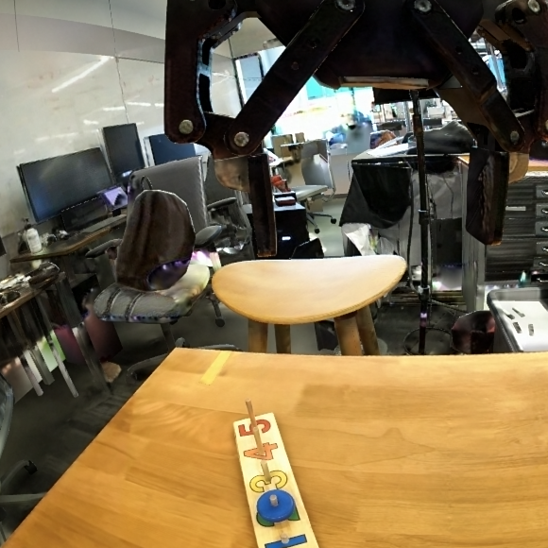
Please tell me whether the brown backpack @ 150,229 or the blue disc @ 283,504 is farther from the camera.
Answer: The brown backpack
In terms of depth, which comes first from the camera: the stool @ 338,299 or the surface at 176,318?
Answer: The stool @ 338,299
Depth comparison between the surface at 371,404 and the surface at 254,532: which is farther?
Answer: The surface at 371,404
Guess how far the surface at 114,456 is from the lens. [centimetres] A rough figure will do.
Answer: Approximately 42 cm
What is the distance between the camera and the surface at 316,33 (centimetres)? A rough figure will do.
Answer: Approximately 10 cm
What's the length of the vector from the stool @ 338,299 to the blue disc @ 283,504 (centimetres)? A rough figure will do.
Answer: Approximately 42 cm
